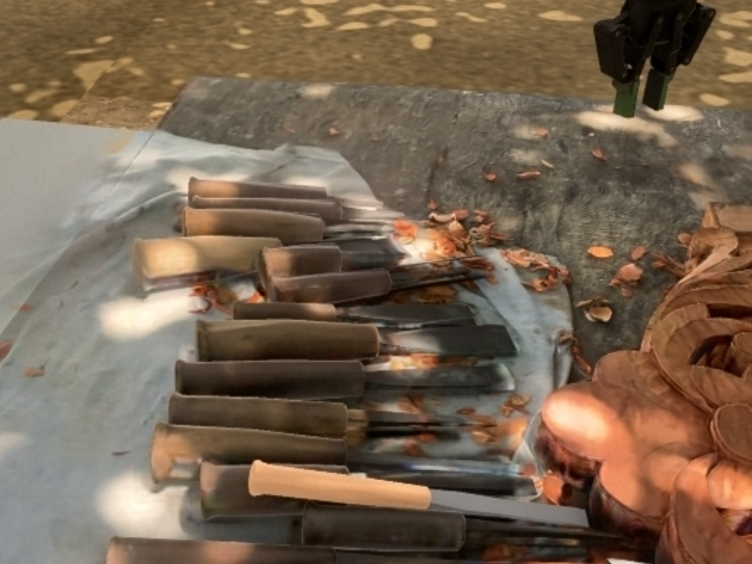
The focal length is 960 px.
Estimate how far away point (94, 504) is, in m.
0.648
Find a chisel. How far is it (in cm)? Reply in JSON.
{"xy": [271, 483], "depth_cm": 59.3}
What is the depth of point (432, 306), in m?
0.815
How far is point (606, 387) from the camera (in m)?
0.704
